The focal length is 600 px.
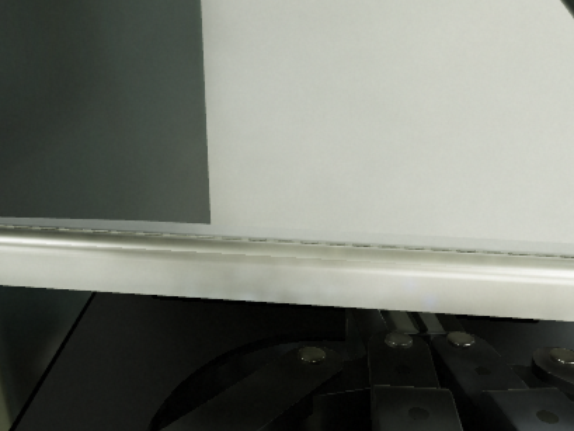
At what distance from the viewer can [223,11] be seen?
514mm

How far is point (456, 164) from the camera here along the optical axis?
20.90 inches

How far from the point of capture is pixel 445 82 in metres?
0.500

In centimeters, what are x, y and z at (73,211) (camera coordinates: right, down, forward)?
(-12.7, -0.3, 35.0)

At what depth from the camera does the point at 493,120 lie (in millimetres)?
506

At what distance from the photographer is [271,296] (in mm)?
79

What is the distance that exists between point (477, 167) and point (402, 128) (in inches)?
2.90

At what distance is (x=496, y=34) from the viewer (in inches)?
18.67

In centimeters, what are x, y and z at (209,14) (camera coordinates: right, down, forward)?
(-6.9, -17.8, 51.8)

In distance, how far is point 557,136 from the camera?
1.642 feet

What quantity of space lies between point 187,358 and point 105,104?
0.702ft

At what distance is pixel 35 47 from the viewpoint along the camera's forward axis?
0.294 m

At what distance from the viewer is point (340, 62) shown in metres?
0.512

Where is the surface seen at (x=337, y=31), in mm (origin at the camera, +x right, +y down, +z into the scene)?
(42, -156, 500)
